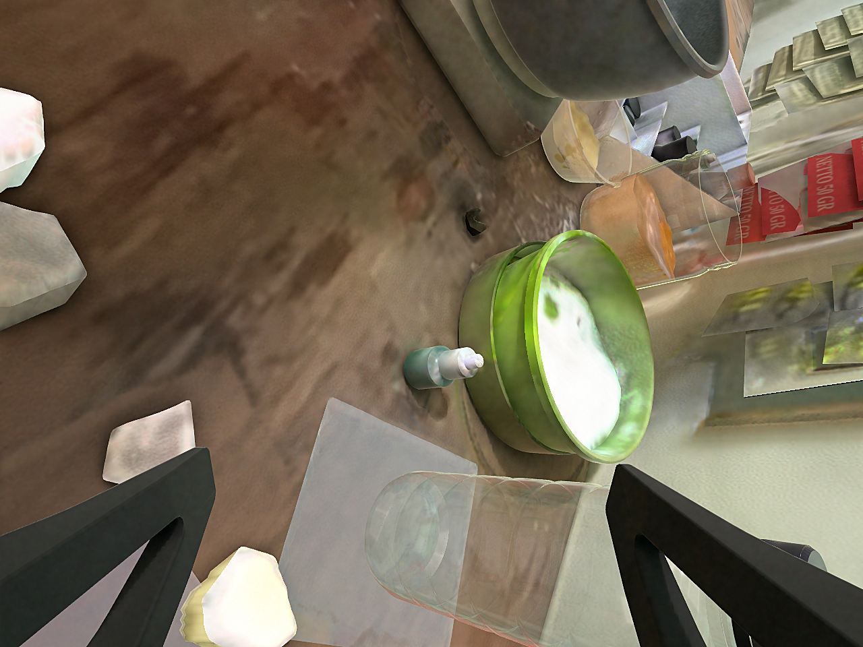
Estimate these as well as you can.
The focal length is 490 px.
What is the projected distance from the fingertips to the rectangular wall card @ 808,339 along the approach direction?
around 22 cm
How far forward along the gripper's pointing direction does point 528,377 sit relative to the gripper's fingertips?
around 17 cm
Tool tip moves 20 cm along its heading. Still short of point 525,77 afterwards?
yes
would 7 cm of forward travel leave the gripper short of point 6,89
yes
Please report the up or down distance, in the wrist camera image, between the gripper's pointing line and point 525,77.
up: 9 cm
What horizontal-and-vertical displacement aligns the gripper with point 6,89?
left: 15 cm / up: 8 cm
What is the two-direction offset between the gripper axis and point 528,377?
right: 6 cm / down: 7 cm
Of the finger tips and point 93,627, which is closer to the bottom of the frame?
point 93,627
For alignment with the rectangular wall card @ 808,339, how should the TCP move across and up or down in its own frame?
right: 27 cm / down: 8 cm
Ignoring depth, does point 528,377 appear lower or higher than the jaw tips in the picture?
higher
